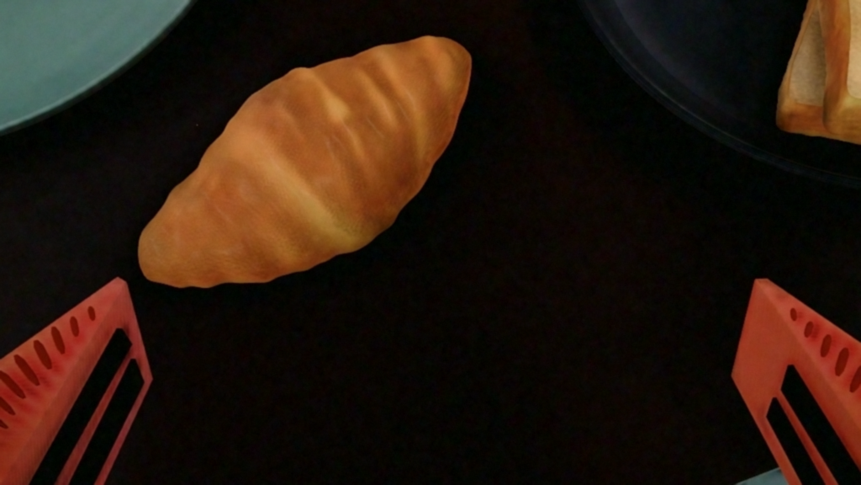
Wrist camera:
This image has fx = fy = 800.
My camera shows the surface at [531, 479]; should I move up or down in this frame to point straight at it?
down
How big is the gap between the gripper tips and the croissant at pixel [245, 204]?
approx. 12 cm
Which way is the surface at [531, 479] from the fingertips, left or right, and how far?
right 3 cm
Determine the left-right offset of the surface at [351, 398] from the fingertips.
left 3 cm
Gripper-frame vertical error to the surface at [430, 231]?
down 5 cm
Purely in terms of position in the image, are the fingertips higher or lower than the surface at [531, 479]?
higher
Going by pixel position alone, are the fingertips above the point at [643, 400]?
yes
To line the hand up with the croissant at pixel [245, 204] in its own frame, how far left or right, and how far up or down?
left 7 cm, down 3 cm
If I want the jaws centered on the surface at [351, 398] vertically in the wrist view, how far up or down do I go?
down 9 cm
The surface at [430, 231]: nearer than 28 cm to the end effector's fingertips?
yes
